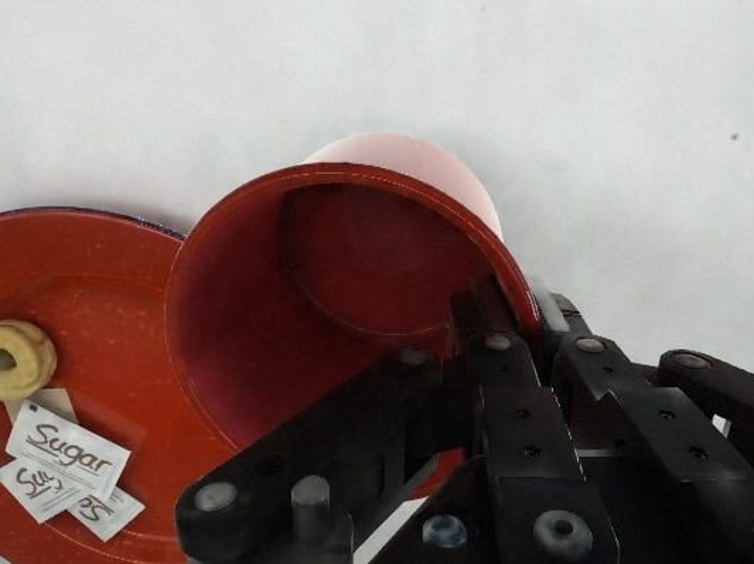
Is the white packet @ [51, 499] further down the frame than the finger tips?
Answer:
Yes
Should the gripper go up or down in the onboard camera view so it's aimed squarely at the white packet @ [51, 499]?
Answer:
Down
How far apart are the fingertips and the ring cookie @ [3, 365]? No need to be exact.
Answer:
28 centimetres
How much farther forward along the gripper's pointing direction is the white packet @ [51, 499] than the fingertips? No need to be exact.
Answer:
13 centimetres
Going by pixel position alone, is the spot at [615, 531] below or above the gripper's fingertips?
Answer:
Below
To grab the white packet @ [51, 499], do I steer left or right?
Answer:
Left
